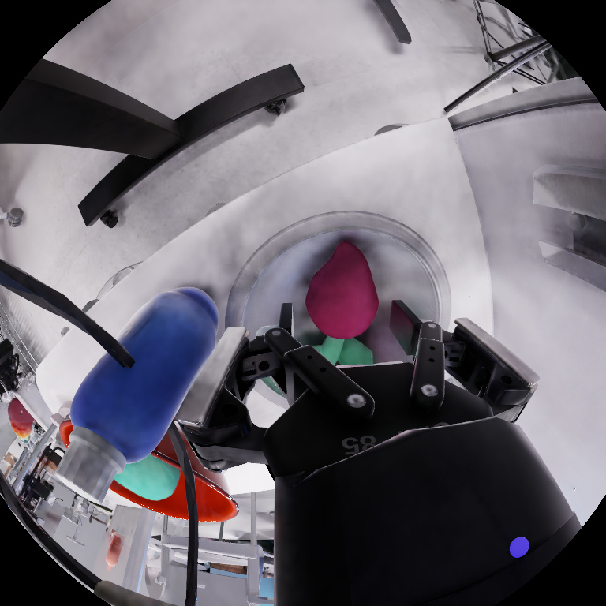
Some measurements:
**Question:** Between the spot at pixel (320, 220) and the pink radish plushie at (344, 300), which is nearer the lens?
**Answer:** spot at pixel (320, 220)

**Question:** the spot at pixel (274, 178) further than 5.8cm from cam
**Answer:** Yes.

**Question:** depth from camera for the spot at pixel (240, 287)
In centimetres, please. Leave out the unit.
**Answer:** 15

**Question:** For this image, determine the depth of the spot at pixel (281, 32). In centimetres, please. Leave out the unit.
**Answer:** 34

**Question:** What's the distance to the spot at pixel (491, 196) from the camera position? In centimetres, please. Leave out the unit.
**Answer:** 11

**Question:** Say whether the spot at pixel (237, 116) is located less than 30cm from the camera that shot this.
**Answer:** No.

